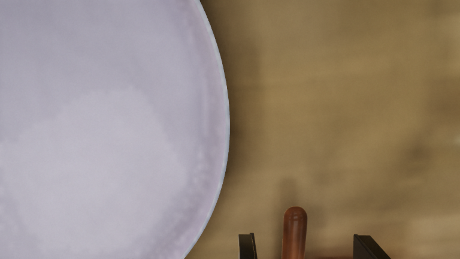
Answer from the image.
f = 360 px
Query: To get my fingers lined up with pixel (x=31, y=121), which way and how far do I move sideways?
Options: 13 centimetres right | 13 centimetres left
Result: 13 centimetres left
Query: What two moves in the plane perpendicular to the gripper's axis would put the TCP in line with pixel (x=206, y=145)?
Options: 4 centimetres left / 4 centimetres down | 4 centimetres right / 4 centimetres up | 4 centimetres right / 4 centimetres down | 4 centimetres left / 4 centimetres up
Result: 4 centimetres left / 4 centimetres up
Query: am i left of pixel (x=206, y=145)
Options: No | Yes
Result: No
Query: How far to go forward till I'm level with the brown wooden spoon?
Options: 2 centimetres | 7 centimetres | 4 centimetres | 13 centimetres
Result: 2 centimetres
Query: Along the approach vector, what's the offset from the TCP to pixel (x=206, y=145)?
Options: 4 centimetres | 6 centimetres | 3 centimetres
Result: 3 centimetres
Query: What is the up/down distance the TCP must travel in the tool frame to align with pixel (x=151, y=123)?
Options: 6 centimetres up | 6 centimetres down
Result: 6 centimetres up
